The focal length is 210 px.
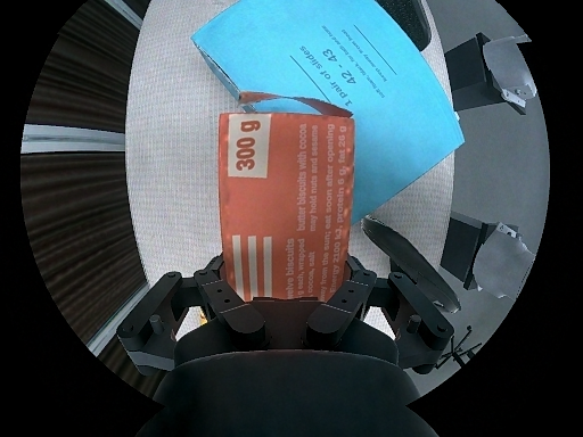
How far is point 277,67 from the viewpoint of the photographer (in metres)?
0.159

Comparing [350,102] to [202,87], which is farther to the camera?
[202,87]

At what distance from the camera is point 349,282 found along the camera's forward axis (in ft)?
0.306

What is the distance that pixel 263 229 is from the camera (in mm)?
124

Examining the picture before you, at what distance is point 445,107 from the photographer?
0.534ft

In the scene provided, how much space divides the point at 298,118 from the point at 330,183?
43mm

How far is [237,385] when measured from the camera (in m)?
0.024

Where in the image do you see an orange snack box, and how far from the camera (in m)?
(267, 166), 0.116 m

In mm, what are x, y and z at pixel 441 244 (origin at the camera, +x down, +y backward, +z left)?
(52, -336, -301)

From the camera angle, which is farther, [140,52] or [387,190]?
[140,52]

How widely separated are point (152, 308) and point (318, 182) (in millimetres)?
110

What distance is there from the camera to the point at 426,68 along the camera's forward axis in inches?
5.94

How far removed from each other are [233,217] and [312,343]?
0.281 feet

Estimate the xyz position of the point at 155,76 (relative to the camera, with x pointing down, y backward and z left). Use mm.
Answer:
(-240, -236, 230)

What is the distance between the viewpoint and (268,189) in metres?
0.119

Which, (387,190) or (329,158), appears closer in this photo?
(329,158)

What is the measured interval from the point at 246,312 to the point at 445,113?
26.2 cm

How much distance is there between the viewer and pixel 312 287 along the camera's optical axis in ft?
0.445
